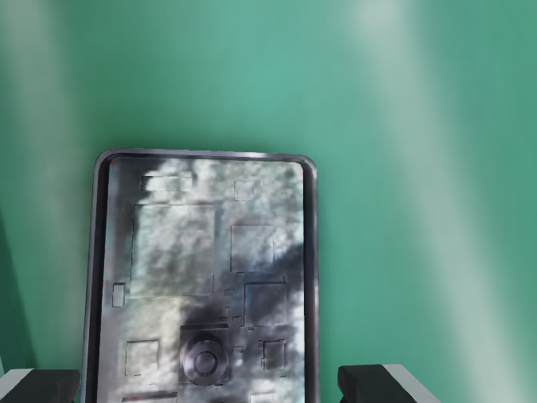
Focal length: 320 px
Which way should the end effector shift to line up with point (156, 157), left or right?
Answer: left
Alignment to point (47, 65), two components please: lateral and vertical. Answer in m. Digits only. Positive means right and down.
Answer: [-0.063, -0.096]
If the hand keeps moving straight where it points, how far until the fingertips are level with point (156, 157), in m? Digits only.
Answer: 0.030
how about point (156, 157), up or down from the gripper's centerline in the gripper cam?
Answer: up
